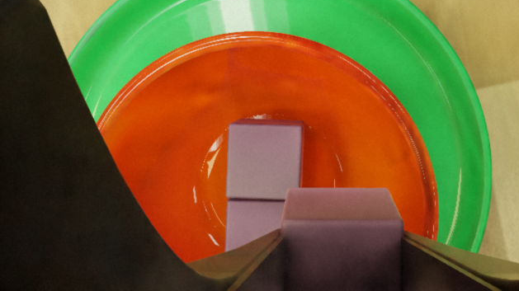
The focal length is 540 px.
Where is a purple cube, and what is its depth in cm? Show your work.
Position in the image: (259, 152)
Endpoints: (263, 199), (266, 119)
Span in the image = sqrt((266 - 263)**2 + (199 - 119)**2) = 80 px
Real span ~ 2.9 cm
Depth = focal length * real span / span in the image = 540 * 2.9 / 80 = 19.6 cm
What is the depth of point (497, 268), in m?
0.07
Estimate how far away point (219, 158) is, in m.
0.21
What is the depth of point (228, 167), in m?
0.18
